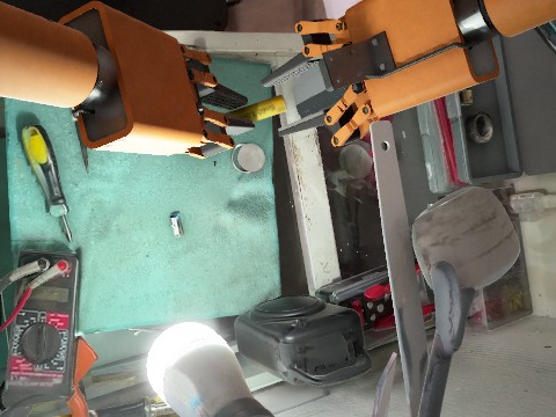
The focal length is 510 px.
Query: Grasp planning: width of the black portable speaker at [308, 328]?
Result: Roughly 0.153 meters.
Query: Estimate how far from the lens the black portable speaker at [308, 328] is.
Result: Its depth is about 0.536 meters.
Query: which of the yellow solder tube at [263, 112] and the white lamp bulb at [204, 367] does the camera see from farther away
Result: The yellow solder tube is further.
